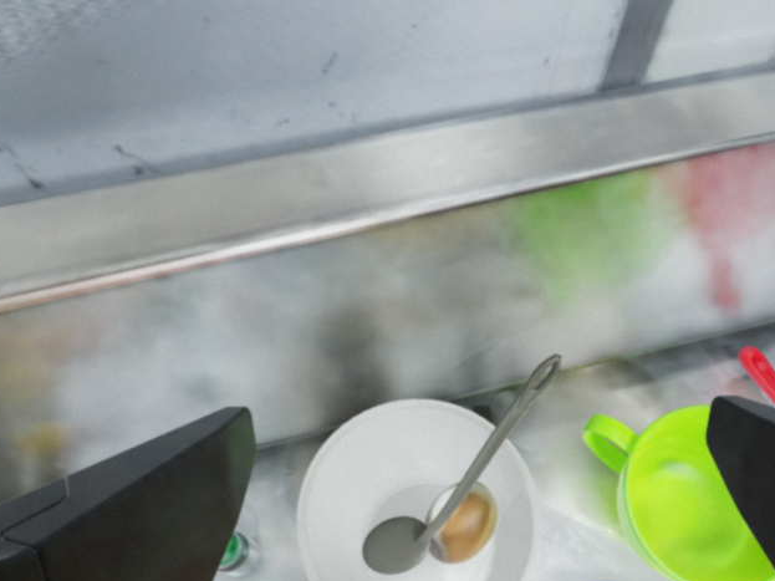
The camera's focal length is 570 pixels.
Suppose you drive the end effector forward by 42 centimetres. Would you still come up short of the metal spoon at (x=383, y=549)? Answer yes or no. No
How far is the point at (x=103, y=274) beyond where the jaws currently end, along the gripper axis? In centimeters, please. Just the number. 3.0
If I wanted my jaws lined up with the point at (x=103, y=274), how far would I slide sideways? In centimeters, please. 8.1 to the left
Which way should I jog the tool to line it up with the metal spoon, left or right? left
